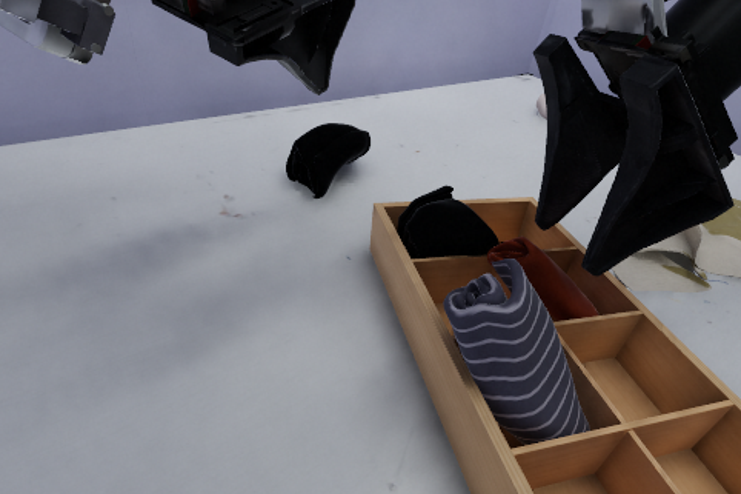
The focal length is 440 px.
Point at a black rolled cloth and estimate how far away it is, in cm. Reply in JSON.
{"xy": [305, 162], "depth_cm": 45.0}
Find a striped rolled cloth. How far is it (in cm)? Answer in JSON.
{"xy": [509, 373], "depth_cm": 22.4}
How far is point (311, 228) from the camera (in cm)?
41.8
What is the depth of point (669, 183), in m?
0.24
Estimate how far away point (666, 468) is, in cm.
26.6
